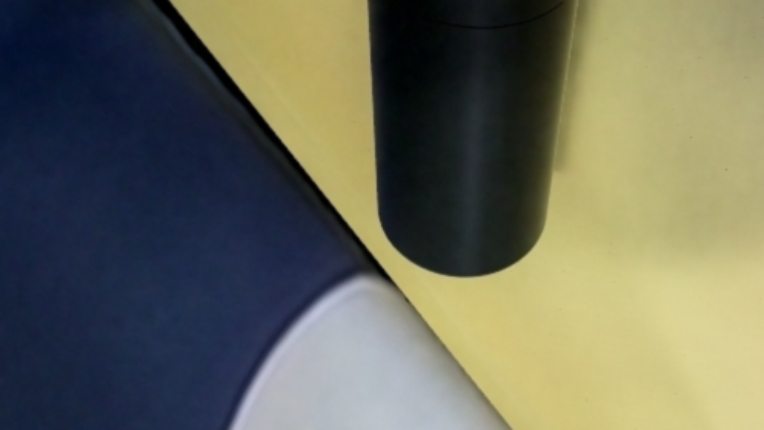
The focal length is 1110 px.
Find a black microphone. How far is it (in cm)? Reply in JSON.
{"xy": [460, 8], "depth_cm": 16.5}
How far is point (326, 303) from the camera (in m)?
0.27
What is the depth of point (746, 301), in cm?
26.4
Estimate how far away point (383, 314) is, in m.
0.29
